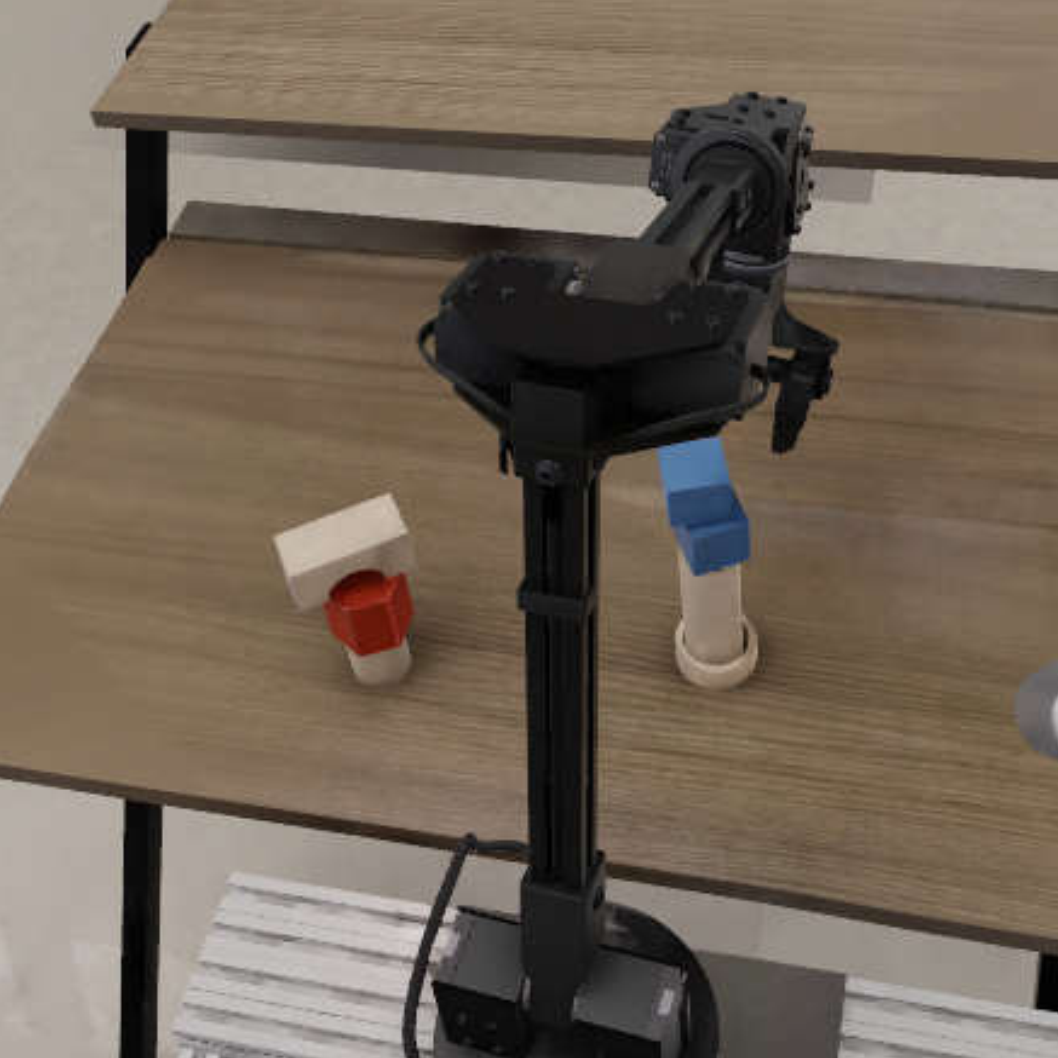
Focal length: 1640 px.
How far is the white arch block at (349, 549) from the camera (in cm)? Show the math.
True span ≈ 6.3 cm
Opposite edges: (285, 574), (406, 529)
Span in the image = √((406 − 285)² + (574 − 529)²) = 129 px
Depth = focal length × true span / span in the image = 1640 × 6.3 / 129 = 80.1 cm
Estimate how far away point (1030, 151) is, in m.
0.947
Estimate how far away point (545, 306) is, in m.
0.518
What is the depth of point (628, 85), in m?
1.028
